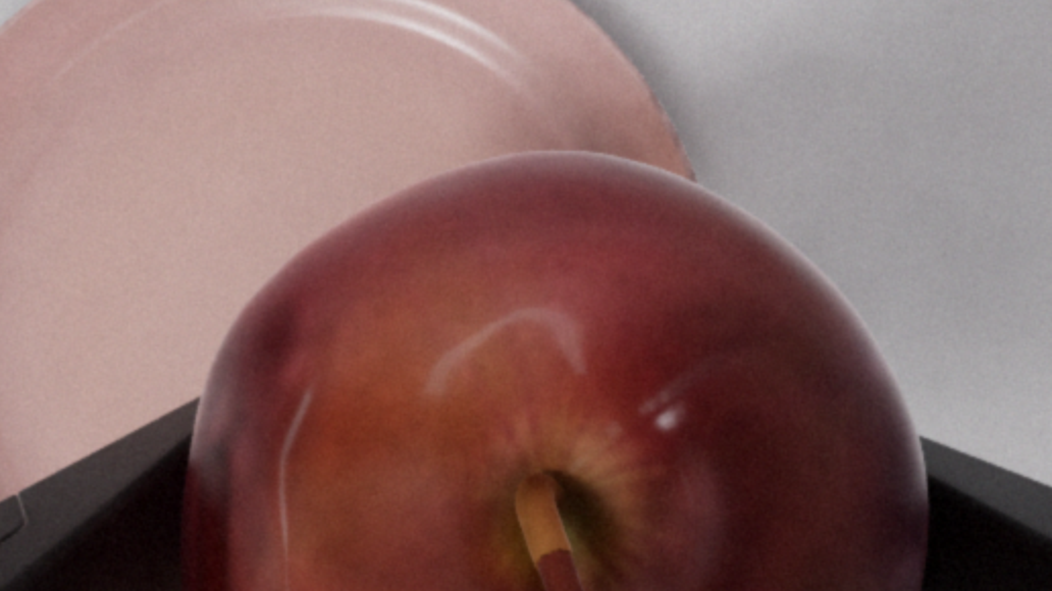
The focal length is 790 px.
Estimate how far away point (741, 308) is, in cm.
6.8
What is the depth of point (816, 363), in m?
0.067
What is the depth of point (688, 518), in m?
0.070
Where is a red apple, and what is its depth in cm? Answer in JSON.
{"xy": [592, 524], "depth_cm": 7.7}
